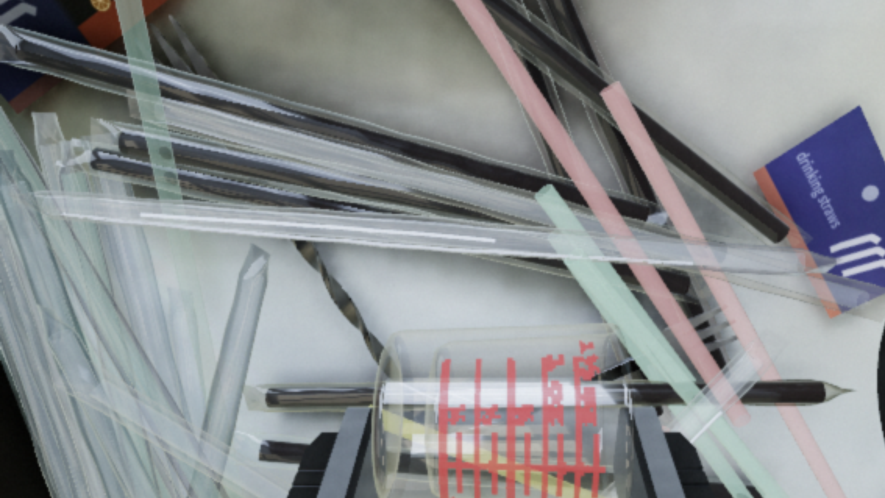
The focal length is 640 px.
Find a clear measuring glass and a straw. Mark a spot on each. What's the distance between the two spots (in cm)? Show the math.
Clear measuring glass: at (456, 401), depth: about 12.7 cm
Straw: at (389, 177), depth: about 17.9 cm
Gap in the image plane: about 5.8 cm
Depth gap = 17.9 - 12.7 = 5.2 cm
Straight-line distance = sqrt(gap in the image plane^2 + depth gap^2) = sqrt(5.8^2 + 5.2^2) = 7.8 cm
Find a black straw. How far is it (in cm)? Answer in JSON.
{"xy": [225, 97], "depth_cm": 17.4}
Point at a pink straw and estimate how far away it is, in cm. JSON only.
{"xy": [598, 202], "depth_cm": 17.4}
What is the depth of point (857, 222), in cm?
20.2
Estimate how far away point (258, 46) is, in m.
0.181
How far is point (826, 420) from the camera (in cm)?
23.2
